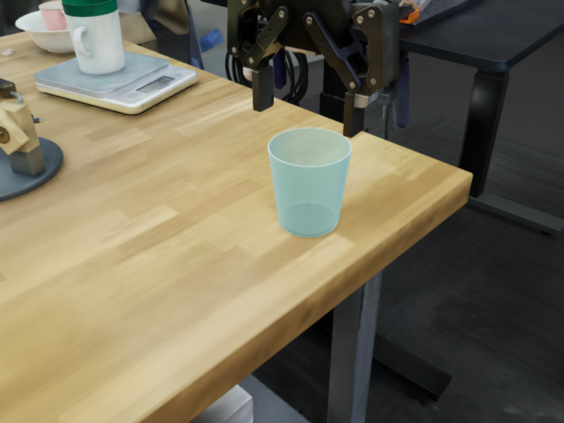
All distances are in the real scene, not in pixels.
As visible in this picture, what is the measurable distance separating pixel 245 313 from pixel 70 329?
13.6 cm

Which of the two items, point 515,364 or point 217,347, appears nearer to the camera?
point 217,347

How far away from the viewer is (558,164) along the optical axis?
2.068 m

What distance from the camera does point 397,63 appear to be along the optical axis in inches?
16.30

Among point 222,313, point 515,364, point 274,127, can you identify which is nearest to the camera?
point 222,313

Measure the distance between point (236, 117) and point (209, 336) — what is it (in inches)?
15.49

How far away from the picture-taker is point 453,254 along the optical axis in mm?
1639

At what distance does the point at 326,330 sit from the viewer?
133.5 centimetres

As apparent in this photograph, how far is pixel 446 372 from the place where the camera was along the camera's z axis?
1282 mm

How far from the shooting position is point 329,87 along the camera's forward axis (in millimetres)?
1022

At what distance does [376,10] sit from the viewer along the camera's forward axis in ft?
1.249

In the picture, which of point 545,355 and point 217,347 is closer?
point 217,347

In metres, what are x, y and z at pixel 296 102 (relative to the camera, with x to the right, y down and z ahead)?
(0.026, -0.201, 1.023)

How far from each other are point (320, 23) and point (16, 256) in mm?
339

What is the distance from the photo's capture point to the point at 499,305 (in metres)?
1.461

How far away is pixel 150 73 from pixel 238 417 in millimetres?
585

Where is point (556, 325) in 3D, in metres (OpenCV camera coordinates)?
(0.692, 0.287, 1.400)

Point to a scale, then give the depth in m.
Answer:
[138, 72], 0.816 m

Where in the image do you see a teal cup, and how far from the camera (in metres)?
(303, 173), 0.474 metres
